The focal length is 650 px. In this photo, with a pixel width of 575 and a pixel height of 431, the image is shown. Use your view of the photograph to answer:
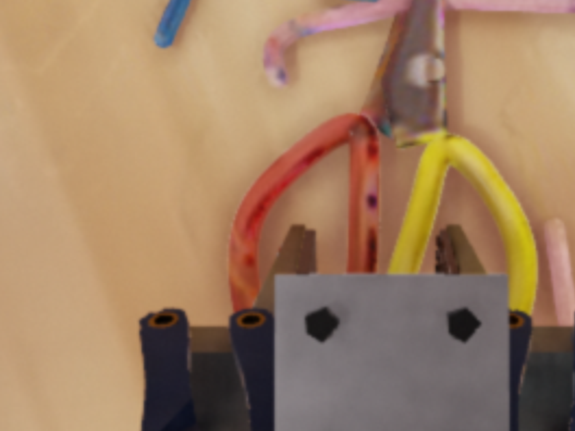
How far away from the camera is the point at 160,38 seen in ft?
0.736

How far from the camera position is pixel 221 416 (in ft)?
0.470

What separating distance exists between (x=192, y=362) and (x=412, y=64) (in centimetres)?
12.1

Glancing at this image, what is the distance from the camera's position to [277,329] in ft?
0.248

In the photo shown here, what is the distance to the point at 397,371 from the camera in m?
0.074

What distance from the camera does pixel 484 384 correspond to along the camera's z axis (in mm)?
73

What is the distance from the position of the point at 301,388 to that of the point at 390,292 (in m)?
0.015

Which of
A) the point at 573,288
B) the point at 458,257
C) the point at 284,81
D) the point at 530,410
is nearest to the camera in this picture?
the point at 530,410

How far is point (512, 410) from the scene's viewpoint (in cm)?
10.7

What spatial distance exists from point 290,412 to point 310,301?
0.042 feet

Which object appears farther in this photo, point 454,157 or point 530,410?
point 454,157

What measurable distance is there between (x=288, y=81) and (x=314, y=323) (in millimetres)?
156

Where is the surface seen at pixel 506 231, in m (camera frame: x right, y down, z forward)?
(0.069, 0.005, 0.197)

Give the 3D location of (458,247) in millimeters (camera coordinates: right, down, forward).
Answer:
(48, 9, 176)

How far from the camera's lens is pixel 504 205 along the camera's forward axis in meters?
0.197

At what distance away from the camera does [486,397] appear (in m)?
0.072

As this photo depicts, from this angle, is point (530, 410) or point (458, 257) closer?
point (530, 410)
